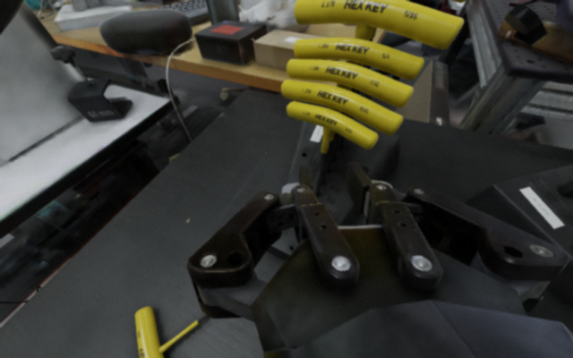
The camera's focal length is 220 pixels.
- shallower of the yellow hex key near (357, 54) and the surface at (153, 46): The yellow hex key near (357, 54)
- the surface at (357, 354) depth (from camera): 3.7 cm
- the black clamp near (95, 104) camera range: 50.4 cm
